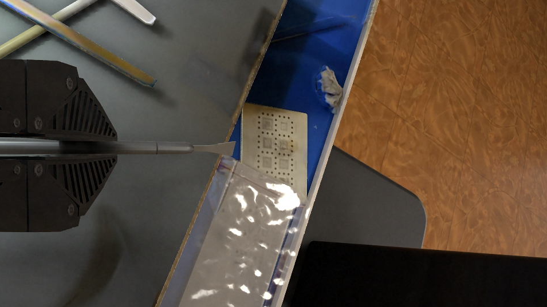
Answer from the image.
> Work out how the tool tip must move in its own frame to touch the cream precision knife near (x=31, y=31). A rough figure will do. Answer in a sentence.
The fingertips will meet the cream precision knife near (x=31, y=31) after a gripper-frame move of 0.05 meters left, 0.07 meters up and 0.03 meters forward.
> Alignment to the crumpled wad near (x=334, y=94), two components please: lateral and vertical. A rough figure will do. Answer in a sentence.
In the wrist camera view, aligning the jaws with the crumpled wad near (x=334, y=94) takes a move of 0.17 meters right and 0.06 meters up.
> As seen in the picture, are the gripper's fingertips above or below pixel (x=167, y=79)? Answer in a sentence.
The gripper's fingertips appear below pixel (x=167, y=79) in the picture.
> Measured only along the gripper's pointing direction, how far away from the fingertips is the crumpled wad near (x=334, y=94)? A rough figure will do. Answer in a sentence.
Projected onto the approach axis, the distance from the fingertips to the crumpled wad near (x=334, y=94) comes to 0.22 meters.
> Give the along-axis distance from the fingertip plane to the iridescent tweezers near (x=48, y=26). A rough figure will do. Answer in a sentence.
Ignoring sideways offset, the iridescent tweezers near (x=48, y=26) are ahead of the fingertips along the gripper's pointing direction by 0.03 meters.
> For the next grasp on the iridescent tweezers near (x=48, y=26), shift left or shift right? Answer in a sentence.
To line up with the iridescent tweezers near (x=48, y=26), the gripper must shift left.
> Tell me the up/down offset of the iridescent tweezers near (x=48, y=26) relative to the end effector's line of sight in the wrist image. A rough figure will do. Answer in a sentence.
In the gripper frame, the iridescent tweezers near (x=48, y=26)'s up/down displacement from the approach line is 0.07 meters up.
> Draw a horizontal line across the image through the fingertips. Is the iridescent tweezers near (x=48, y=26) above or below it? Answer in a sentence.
In the image, the iridescent tweezers near (x=48, y=26) is above the fingertips.
